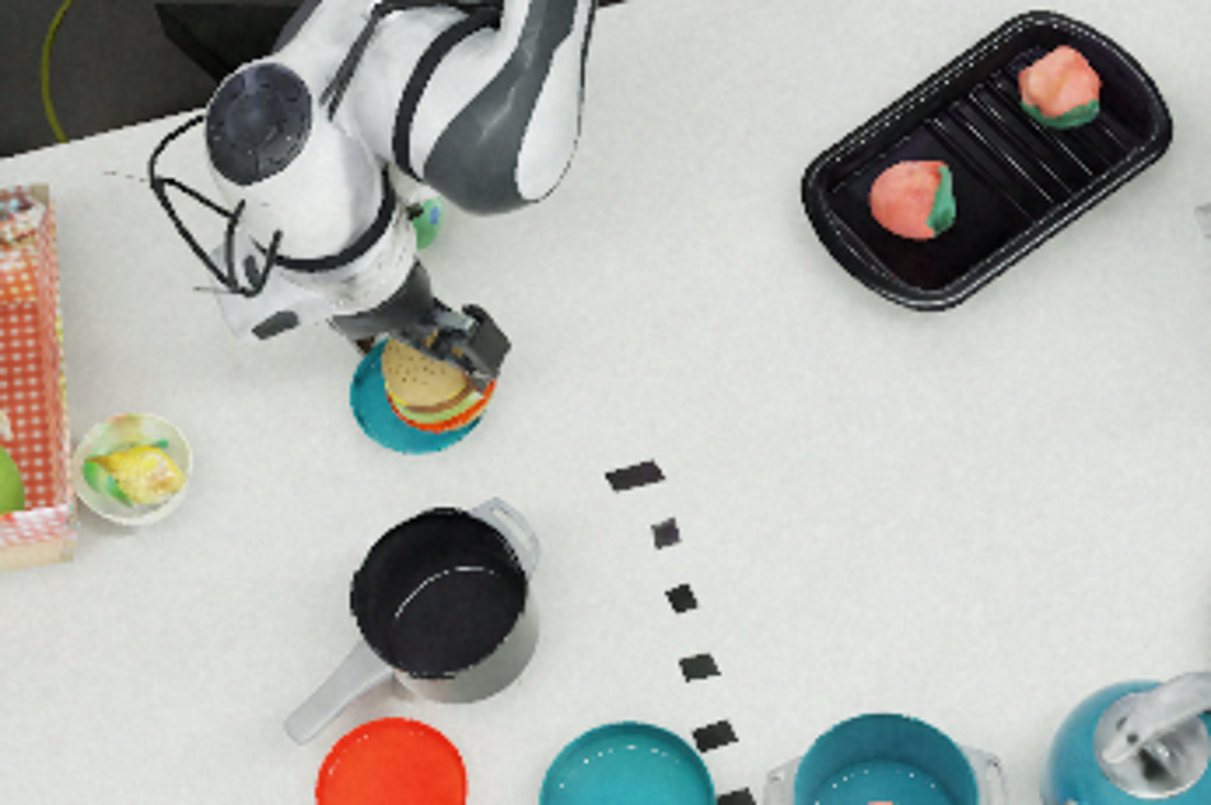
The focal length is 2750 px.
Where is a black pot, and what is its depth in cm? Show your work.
Pixel: (432, 565)
Opposite edges: (387, 532), (428, 699)
Size in pixels = sqrt((428 - 387)^2 + (699 - 532)^2) = 172 px
Real size: about 11.2 cm
Distance = focal length * real size / size in pixels = 2750 * 11.2 / 172 = 179.1 cm
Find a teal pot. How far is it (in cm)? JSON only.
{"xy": [834, 792], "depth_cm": 176.9}
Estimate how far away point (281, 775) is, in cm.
182.1
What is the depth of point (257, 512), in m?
1.897
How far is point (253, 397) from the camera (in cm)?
193.2
